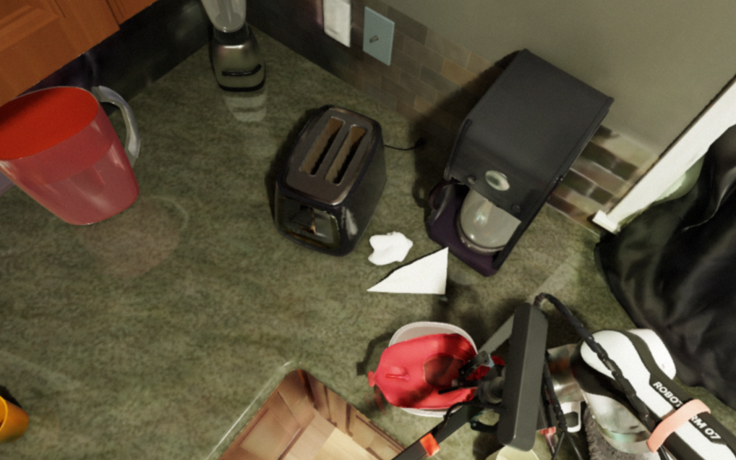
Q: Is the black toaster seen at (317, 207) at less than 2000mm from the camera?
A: Yes
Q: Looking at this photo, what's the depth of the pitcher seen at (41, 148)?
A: About 861mm
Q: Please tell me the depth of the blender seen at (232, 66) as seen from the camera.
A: About 1197mm
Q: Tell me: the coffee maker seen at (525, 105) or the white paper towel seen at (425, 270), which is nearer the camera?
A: The coffee maker
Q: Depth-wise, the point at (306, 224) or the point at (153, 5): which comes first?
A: The point at (306, 224)
